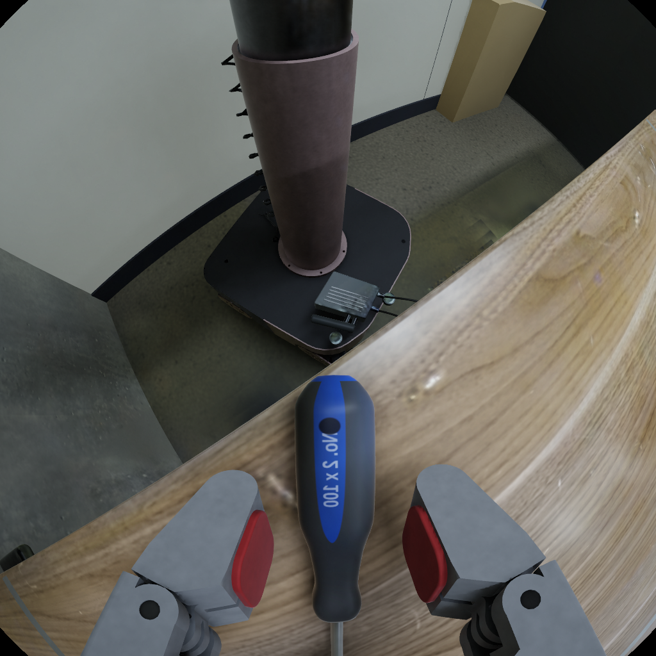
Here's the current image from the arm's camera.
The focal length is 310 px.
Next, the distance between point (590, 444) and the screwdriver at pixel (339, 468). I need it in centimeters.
15.9

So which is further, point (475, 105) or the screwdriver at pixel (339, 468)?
point (475, 105)

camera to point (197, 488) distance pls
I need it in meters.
0.126

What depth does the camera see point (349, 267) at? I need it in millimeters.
820

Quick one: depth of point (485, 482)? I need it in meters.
0.126

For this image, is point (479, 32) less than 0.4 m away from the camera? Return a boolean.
false

